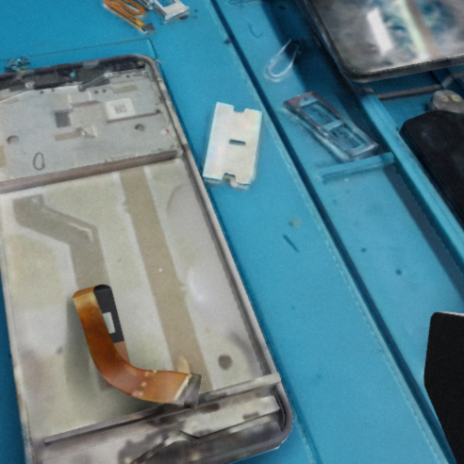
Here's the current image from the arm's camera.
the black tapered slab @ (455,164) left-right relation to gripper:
right
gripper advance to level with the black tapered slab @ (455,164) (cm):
13
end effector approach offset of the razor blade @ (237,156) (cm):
14
